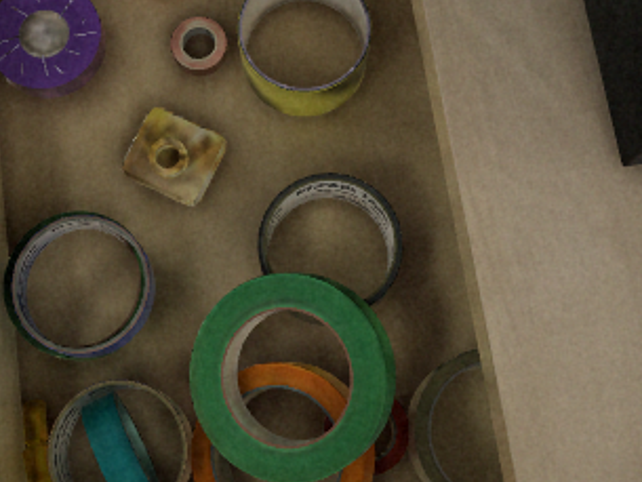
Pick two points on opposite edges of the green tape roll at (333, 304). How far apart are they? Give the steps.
True size ≈ 11.9 cm
Edges: (189, 377), (395, 377)
Apparent size = 395 − 189 = 206 px
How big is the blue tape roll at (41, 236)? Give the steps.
True size ≈ 8.5 cm
Edges: (31, 236), (132, 336)
Apparent size = √((132 − 31)² + (336 − 236)²) = 142 px
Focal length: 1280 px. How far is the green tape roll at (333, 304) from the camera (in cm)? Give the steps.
Depth = focal length × true size ÷ apparent size = 1280 × 11.9 ÷ 206 = 73.9 cm
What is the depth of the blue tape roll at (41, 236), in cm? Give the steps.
Depth = focal length × true size ÷ apparent size = 1280 × 8.5 ÷ 142 = 76.6 cm
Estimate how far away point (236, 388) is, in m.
0.74
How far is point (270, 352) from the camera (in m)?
0.79
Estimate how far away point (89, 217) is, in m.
0.76
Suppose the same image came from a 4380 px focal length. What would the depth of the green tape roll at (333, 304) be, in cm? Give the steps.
Depth = focal length × true size ÷ apparent size = 4380 × 11.9 ÷ 206 = 253.0 cm
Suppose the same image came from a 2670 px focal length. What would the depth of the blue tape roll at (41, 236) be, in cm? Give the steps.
Depth = focal length × true size ÷ apparent size = 2670 × 8.5 ÷ 142 = 159.8 cm
